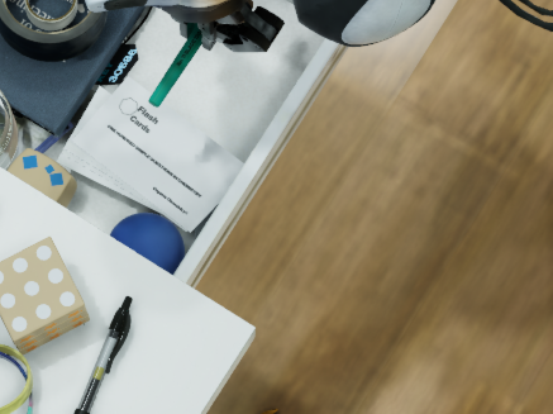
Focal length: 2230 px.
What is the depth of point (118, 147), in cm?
186.0
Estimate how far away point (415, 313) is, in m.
2.331
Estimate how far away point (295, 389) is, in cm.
231.7
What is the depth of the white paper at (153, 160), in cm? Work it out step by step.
Physical span ≈ 7.4 cm
Edge pixels: (133, 187), (186, 119)
Apparent span = √((186 − 133)² + (187 − 119)²) = 86 px
Depth = focal length × physical span / apparent span = 2230 × 7.4 / 86 = 191.9 cm
